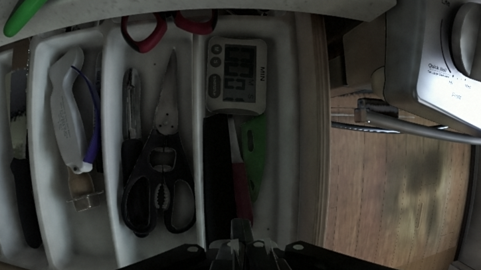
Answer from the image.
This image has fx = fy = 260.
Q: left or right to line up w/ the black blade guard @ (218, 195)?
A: left
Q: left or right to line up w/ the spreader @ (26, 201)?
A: left
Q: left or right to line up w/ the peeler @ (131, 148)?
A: left
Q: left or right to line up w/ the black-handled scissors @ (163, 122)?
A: left
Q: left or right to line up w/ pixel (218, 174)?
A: left
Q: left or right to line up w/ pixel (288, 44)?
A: right
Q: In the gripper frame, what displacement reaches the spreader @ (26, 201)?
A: 26.0 cm to the left / 1.8 cm down / 8.5 cm forward
